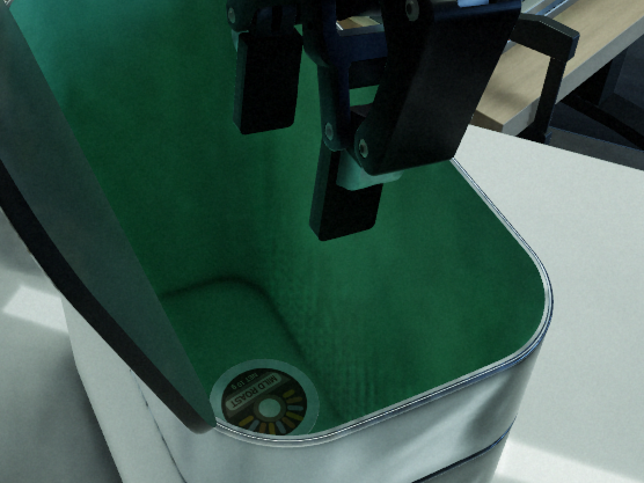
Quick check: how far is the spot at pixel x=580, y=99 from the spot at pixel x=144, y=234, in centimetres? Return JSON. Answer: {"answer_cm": 152.0}
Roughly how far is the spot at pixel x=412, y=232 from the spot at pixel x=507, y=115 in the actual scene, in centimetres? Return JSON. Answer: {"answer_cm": 51.4}
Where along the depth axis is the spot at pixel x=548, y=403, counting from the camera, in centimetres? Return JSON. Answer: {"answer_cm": 52.4}
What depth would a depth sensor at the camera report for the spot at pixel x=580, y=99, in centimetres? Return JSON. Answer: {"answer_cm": 188.2}
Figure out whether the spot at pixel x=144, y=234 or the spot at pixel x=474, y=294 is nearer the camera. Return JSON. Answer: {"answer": "spot at pixel x=474, y=294"}
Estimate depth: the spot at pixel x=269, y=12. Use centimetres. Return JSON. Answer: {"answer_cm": 32.2}
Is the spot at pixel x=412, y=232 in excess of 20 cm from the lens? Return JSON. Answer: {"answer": true}
